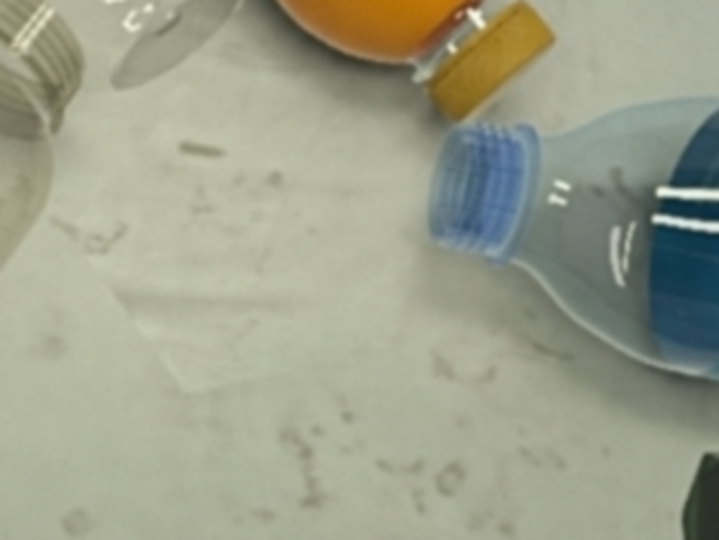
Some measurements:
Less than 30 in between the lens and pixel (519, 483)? Yes
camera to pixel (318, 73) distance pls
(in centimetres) 45.4 cm
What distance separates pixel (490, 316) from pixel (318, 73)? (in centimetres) 8.5 cm
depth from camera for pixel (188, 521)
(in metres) 0.396 m
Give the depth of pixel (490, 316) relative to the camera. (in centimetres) 44.3 cm
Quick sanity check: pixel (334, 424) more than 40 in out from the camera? No
